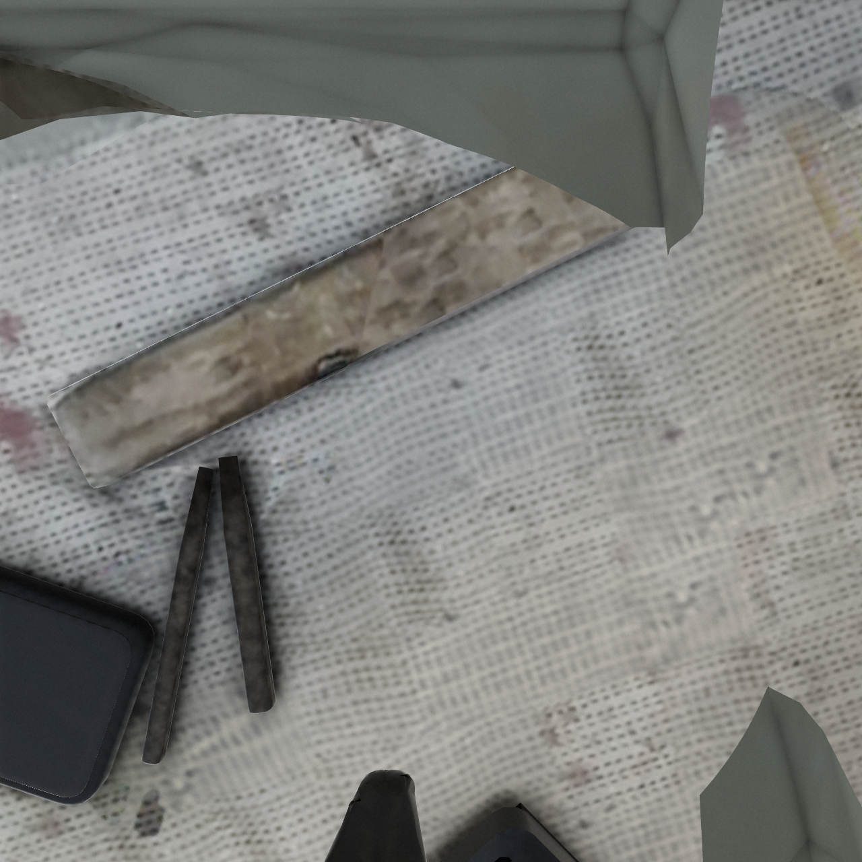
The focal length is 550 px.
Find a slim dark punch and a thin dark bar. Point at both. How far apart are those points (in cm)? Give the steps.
Slim dark punch: at (177, 652), depth ≈ 20.0 cm
Thin dark bar: at (235, 514), depth ≈ 19.6 cm
Offset in the image plane ≈ 5.6 cm
Depth offset = 20.0 - 19.6 = 0.4 cm
Distance = √(offset in the image plane² + depth offset²) = √(5.6² + 0.4²) = 5.6 cm
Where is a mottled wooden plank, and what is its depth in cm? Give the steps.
Position in the image: (357, 316)
Edges: (315, 264), (363, 360)
Size in the image = √((363 - 315)² + (360 - 264)²) = 107 px
Physical size ≈ 3.7 cm
Depth = focal length · physical size / size in the image = 550 · 3.7 / 107 = 19.0 cm
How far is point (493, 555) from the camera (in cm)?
20.8
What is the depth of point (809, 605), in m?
0.211
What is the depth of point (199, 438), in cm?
19.4
